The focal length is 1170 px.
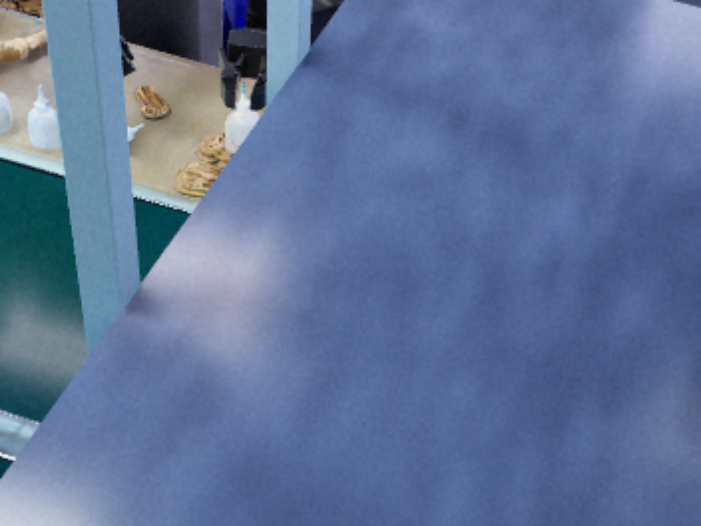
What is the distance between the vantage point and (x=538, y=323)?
1105 millimetres

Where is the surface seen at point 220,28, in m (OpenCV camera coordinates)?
(-0.227, -0.411, 2.077)

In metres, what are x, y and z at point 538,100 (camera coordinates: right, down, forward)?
(0.225, -0.194, 1.377)

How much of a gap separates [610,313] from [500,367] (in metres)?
0.138

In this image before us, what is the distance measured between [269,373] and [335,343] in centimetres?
6.9

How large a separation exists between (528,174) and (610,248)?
137mm

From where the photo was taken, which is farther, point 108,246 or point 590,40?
point 590,40

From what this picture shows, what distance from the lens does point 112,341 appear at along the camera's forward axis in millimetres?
1059

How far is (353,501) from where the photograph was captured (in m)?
0.948

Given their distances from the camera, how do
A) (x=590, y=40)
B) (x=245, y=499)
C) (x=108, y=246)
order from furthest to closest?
(x=590, y=40) → (x=108, y=246) → (x=245, y=499)

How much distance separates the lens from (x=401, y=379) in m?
1.045

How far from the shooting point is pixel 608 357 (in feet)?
3.536

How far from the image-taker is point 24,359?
1418 mm

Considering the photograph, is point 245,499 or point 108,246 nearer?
point 245,499

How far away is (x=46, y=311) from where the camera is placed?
147.6cm

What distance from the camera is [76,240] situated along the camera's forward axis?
104.2 centimetres

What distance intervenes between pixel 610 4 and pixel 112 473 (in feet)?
3.141
